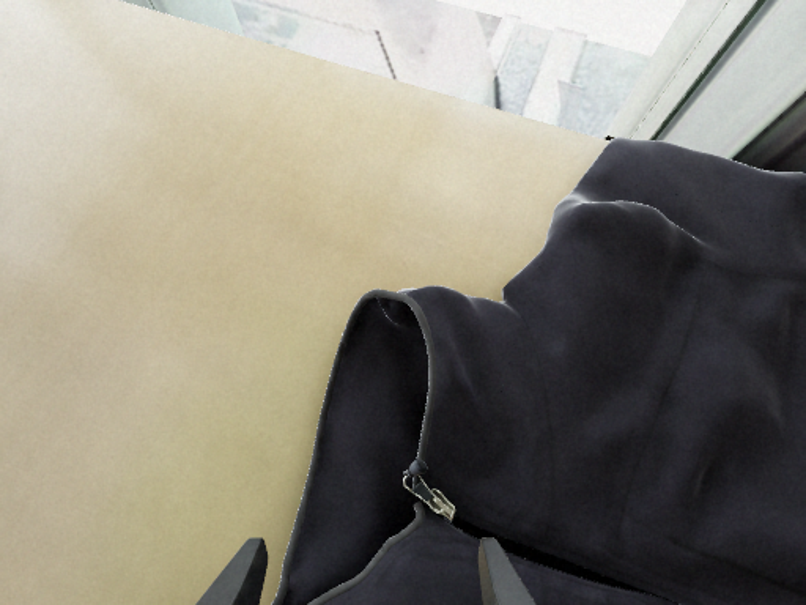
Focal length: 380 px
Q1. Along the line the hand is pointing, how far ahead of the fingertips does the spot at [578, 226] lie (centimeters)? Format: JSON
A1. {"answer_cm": 13.6}

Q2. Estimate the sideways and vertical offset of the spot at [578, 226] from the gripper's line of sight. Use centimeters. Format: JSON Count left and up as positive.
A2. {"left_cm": -10.2, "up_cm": 5.6}

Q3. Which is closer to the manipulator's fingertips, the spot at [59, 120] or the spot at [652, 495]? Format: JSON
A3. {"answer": "spot at [652, 495]"}

